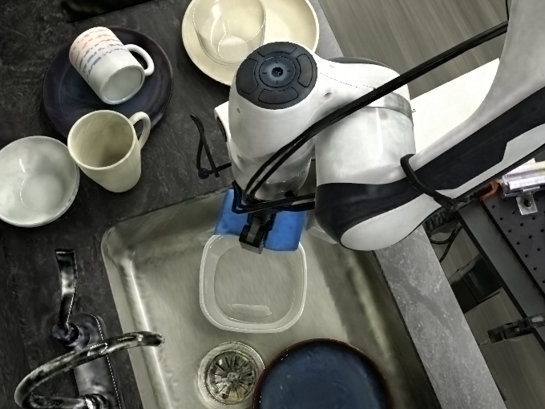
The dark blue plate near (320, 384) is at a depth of 0.920 meters.
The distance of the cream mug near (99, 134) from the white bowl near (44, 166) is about 0.112 meters.
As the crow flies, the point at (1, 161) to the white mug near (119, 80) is 0.213 meters.
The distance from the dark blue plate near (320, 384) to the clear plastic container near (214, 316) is 0.203 meters.
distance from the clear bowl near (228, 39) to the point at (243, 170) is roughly 0.469 meters
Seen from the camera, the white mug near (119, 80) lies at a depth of 0.919 meters.
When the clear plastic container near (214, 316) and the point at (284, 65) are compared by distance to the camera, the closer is the point at (284, 65).
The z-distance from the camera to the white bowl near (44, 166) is 0.914 meters.
